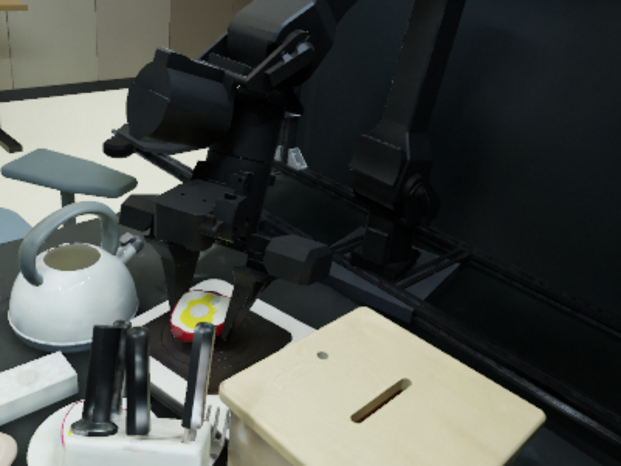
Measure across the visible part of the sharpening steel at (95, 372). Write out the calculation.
Physical size ≈ 5.5 cm
Edges: (94, 436), (97, 325)
Size in the image = √((97 - 94)² + (436 - 325)²) = 111 px
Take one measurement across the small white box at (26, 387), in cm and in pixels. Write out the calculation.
Physical size ≈ 4.0 cm
Edges: (18, 367), (36, 410)
Size in the image = √((36 - 18)² + (410 - 367)²) = 47 px
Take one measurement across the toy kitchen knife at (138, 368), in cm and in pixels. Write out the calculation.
Physical size ≈ 5.5 cm
Edges: (138, 326), (138, 436)
Size in the image = 436 - 326 = 110 px
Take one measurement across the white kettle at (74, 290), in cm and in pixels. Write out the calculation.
Physical size ≈ 14.1 cm
Edges: (69, 352), (82, 201)
Size in the image = √((82 - 69)² + (352 - 201)²) = 152 px
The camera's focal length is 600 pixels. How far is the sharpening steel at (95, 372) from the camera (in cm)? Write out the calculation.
Distance = focal length × physical size / size in the image = 600 × 5.5 / 111 = 29.7 cm
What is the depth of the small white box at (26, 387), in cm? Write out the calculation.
Distance = focal length × physical size / size in the image = 600 × 4.0 / 47 = 51.1 cm
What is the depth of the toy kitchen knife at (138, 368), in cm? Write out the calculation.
Distance = focal length × physical size / size in the image = 600 × 5.5 / 110 = 30.0 cm
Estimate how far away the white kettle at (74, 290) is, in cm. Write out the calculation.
Distance = focal length × physical size / size in the image = 600 × 14.1 / 152 = 55.7 cm
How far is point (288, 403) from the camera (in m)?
0.370
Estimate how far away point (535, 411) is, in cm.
38.0
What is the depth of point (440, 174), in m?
0.856
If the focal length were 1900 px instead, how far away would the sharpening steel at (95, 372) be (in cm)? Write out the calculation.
Distance = focal length × physical size / size in the image = 1900 × 5.5 / 111 = 94.1 cm
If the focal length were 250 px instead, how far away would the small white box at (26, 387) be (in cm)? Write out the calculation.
Distance = focal length × physical size / size in the image = 250 × 4.0 / 47 = 21.3 cm
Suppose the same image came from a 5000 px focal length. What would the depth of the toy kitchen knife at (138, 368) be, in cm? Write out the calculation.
Distance = focal length × physical size / size in the image = 5000 × 5.5 / 110 = 250.0 cm
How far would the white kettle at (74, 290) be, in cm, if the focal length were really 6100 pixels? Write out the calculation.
Distance = focal length × physical size / size in the image = 6100 × 14.1 / 152 = 565.9 cm
